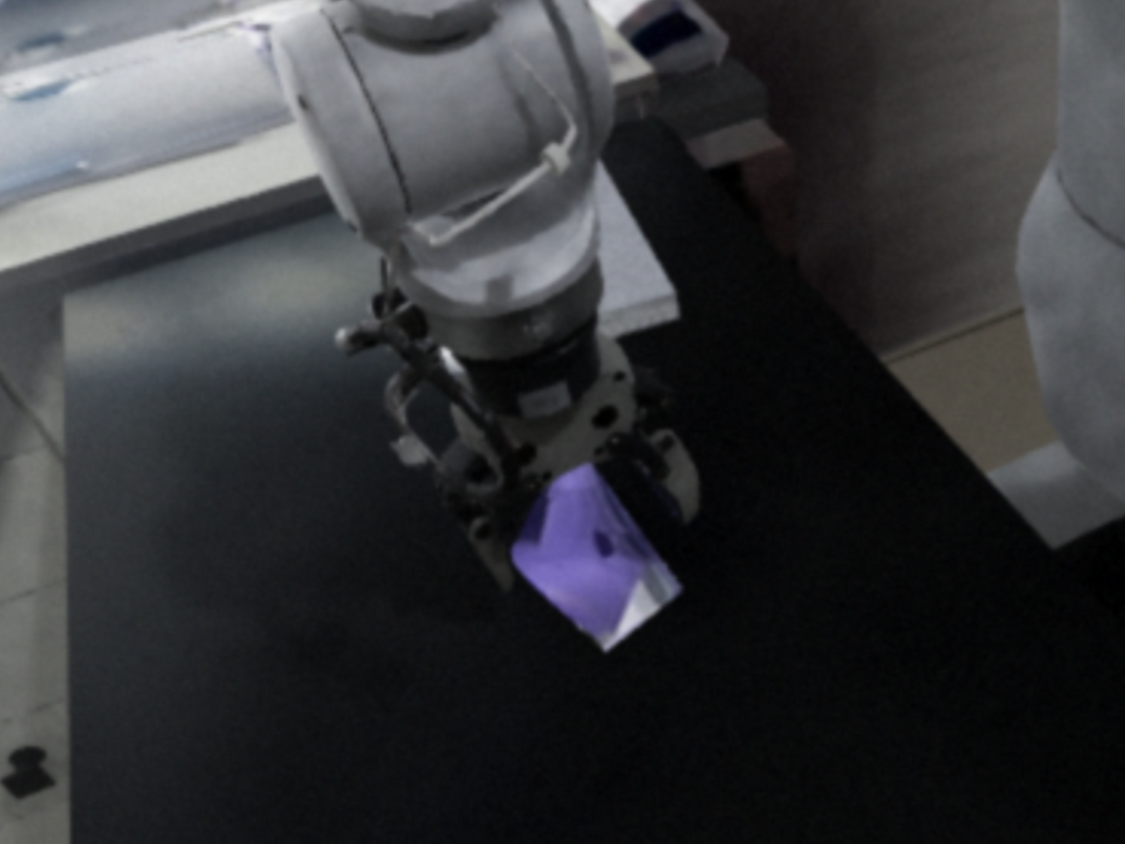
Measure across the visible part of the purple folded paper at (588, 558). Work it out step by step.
Real size: about 5.9 cm
Edges: (545, 593), (633, 523)
Size in pixels = sqrt((633 - 545)^2 + (593 - 523)^2) = 112 px
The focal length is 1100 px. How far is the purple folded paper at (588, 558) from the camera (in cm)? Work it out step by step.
Depth = focal length * real size / size in pixels = 1100 * 5.9 / 112 = 57.9 cm
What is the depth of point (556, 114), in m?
0.367
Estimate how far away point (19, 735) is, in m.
1.070
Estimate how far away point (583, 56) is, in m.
0.363
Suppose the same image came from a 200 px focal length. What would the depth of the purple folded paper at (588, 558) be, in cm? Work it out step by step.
Depth = focal length * real size / size in pixels = 200 * 5.9 / 112 = 10.5 cm
